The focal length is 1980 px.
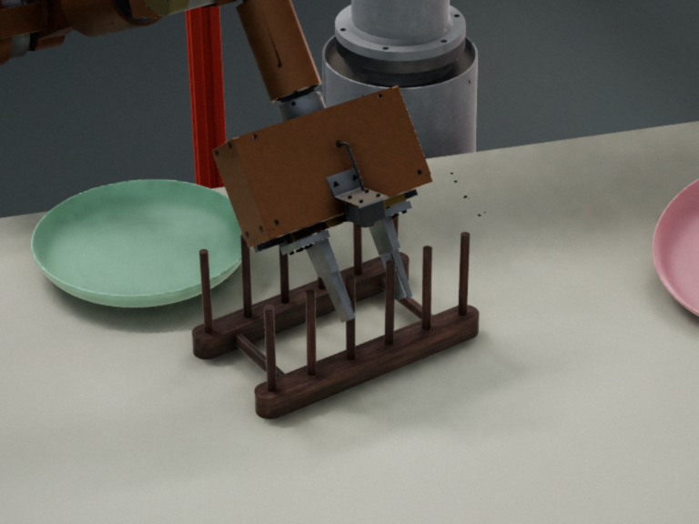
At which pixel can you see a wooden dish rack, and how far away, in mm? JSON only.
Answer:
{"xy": [300, 381], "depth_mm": 1565}

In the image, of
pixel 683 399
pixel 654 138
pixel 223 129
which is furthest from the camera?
pixel 223 129

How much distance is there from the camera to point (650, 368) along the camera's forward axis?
1610 mm

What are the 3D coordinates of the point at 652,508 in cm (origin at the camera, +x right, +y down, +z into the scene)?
(22.4, 18.3, 146.2)

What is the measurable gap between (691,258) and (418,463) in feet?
1.178

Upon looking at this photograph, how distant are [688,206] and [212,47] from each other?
40.59 inches

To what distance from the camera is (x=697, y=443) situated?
60.13 inches

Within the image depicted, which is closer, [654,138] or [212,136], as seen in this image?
[654,138]

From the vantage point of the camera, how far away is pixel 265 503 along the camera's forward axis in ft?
4.828

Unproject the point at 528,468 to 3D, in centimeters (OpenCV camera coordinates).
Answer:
(13.6, 15.7, 150.4)

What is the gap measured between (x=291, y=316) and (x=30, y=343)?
0.219 meters

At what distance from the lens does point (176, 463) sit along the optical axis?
151.2cm

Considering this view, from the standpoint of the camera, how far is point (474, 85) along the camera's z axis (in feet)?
6.720

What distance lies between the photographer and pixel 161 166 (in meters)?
3.392

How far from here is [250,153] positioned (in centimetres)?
152.0

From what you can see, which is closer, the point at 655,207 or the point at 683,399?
the point at 683,399

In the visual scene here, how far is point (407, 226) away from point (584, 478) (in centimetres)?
38.5

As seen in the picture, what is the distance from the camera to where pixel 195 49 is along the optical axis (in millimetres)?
2623
